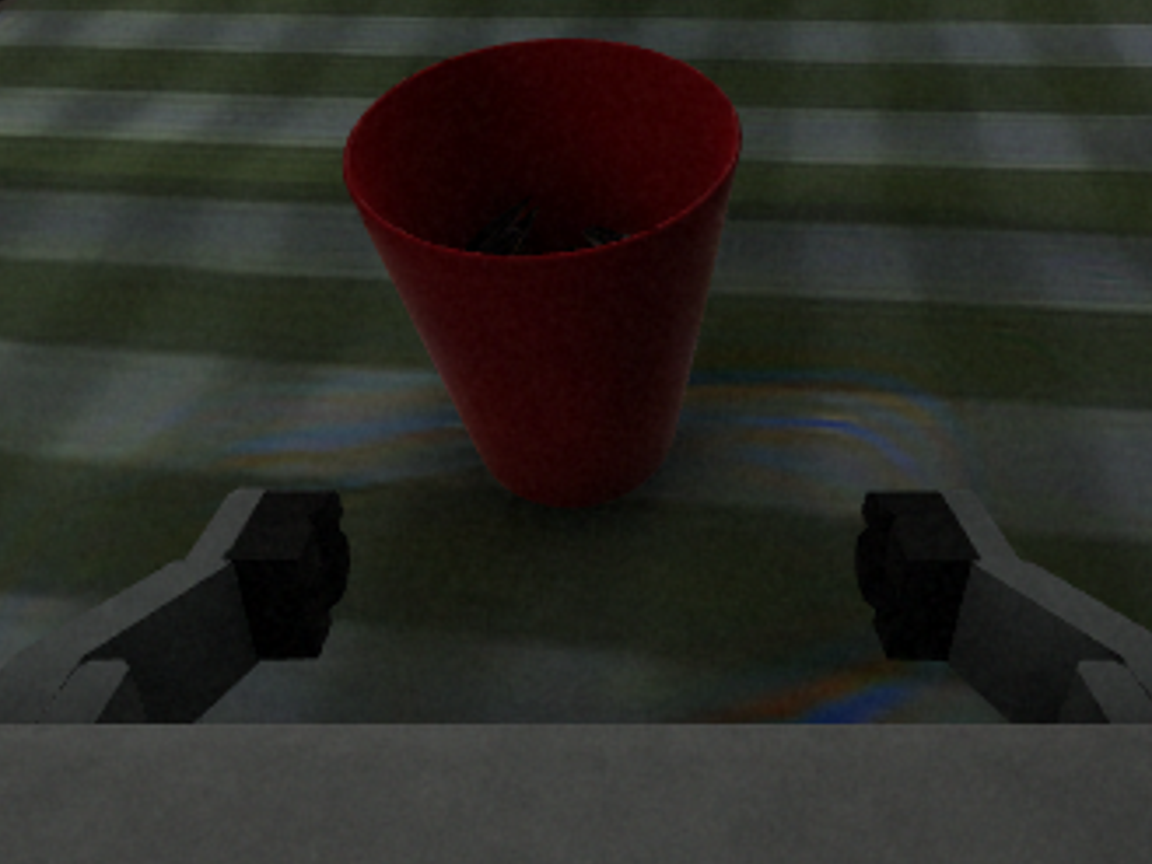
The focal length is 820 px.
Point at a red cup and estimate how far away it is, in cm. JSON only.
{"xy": [576, 127], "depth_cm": 17.3}
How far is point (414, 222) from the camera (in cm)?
16.3
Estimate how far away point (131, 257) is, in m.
0.252
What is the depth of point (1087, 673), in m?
0.087
